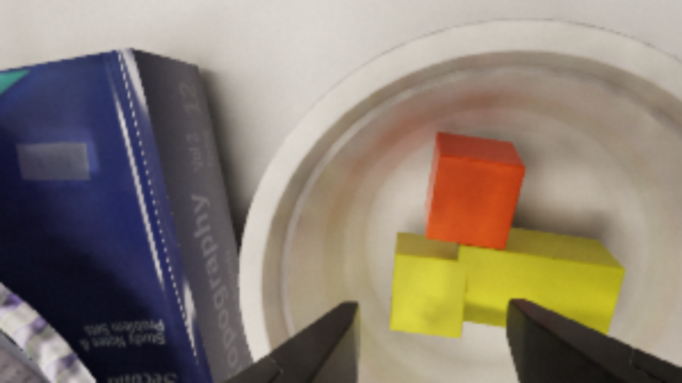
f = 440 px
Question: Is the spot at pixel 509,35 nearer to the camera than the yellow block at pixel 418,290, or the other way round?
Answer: spot at pixel 509,35

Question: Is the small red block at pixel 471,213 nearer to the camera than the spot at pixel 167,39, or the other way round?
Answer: small red block at pixel 471,213

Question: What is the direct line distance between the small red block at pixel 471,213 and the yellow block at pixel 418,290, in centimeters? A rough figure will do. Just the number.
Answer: 3

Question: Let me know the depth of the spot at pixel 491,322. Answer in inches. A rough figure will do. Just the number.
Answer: 6

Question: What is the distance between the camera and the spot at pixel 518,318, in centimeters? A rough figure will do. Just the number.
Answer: 9

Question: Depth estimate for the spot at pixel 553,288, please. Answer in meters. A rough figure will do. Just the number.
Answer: 0.14

